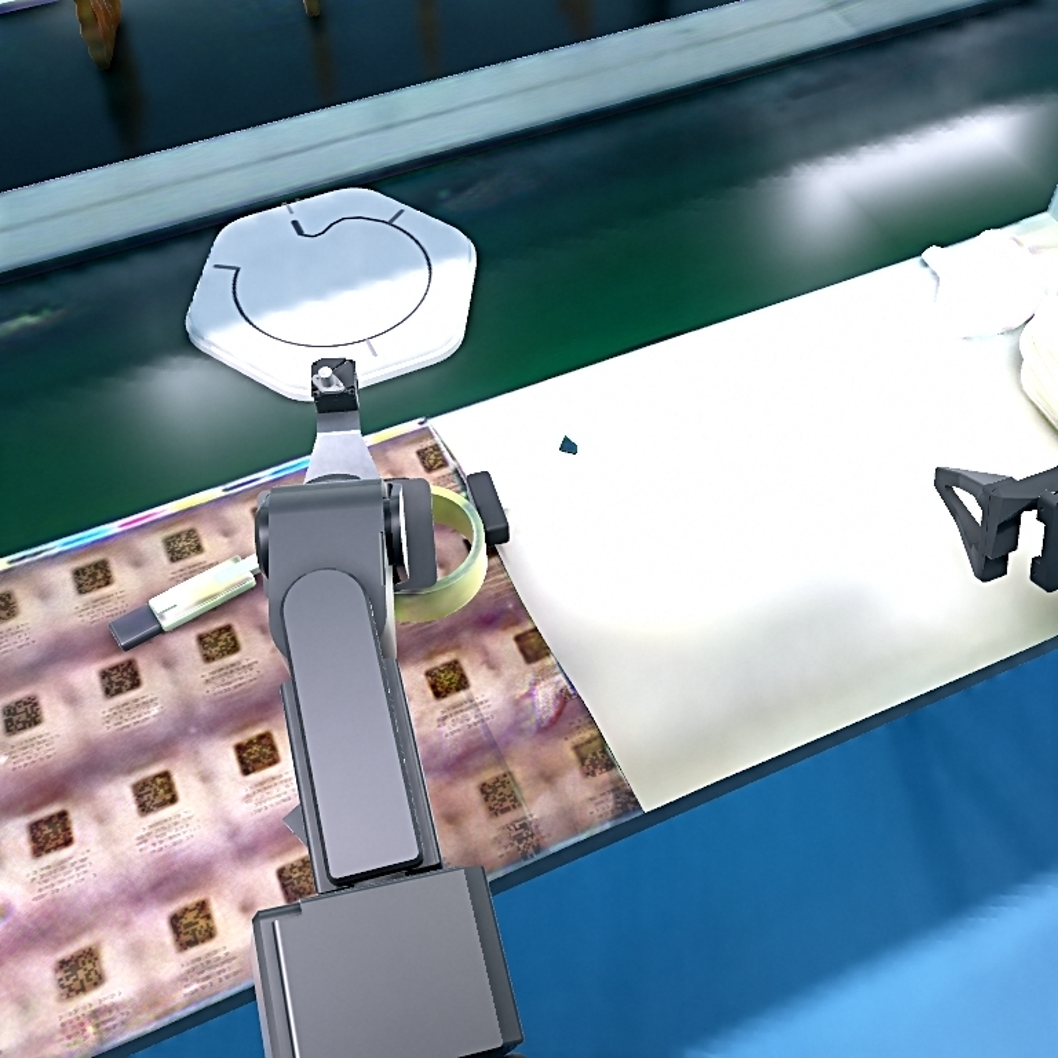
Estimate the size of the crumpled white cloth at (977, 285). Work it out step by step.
Actual size ≈ 8.6 cm
Edges: (938, 294), (1039, 271)
Size in pixels = √((1039 - 938)² + (294 - 271)²) = 104 px
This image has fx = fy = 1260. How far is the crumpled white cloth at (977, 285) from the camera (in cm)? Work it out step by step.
Distance = focal length · actual size / size in pixels = 1260 · 8.6 / 104 = 104.2 cm
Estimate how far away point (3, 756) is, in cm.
81.7
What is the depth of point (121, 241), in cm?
114.0
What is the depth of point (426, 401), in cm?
102.7
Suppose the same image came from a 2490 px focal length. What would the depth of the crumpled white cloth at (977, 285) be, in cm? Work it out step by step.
Distance = focal length · actual size / size in pixels = 2490 · 8.6 / 104 = 205.9 cm
